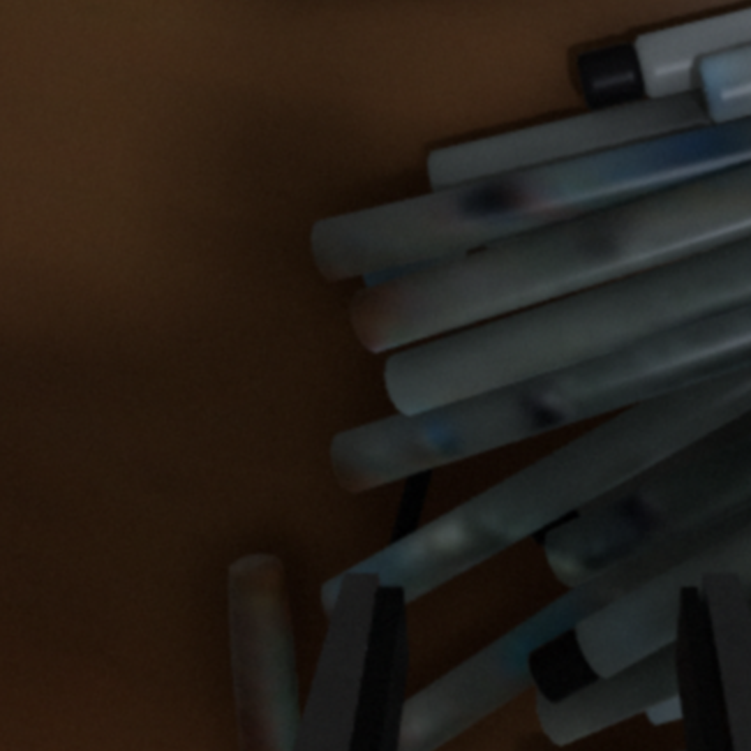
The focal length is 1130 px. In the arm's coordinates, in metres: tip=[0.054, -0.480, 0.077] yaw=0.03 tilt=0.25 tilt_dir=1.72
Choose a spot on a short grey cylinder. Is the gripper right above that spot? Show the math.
Short grey cylinder: at (271, 696)
Going straight down, the gripper lands at: (548, 474)
Offset right in the image ≈ -0.046 m
Offset up in the image ≈ -0.043 m
Image right, in the arm's axes = (cos(yaw), sin(yaw)) = (cos(0.03), sin(0.03)) = (1.000, 0.030)
Image up, in the arm's axes = (-sin(yaw), cos(yaw)) = (-0.030, 1.000)
Move = offset right × image right + offset up × image up = -0.046 × (1.000, 0.030) + (-0.043) × (-0.030, 1.000) = (-0.045, -0.044) m
Goal = tip + move = (0.054, -0.480) + (-0.045, -0.044) = (0.009, -0.524) m
Distance to move = √((-0.045)² + (-0.044)²) = 0.063 m
Lined up (within 0.02 m)? 0.063 ≥ 0.02, so no
